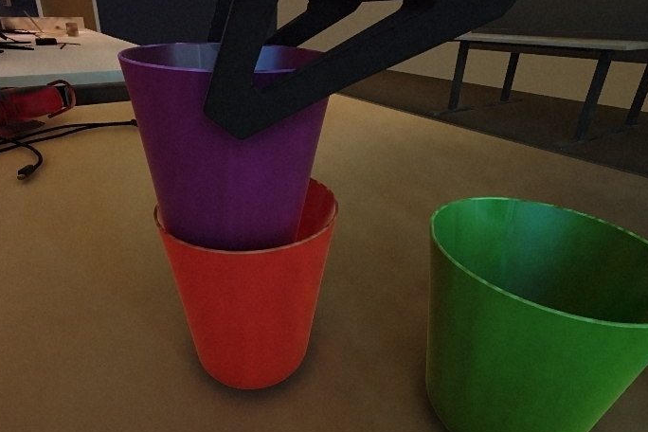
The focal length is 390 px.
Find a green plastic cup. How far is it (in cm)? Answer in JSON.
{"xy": [598, 294], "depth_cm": 15.4}
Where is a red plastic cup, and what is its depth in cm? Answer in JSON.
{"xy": [249, 315], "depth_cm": 14.9}
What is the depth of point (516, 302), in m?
0.112
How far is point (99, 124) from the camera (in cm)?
56.6
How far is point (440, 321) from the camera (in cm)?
14.6
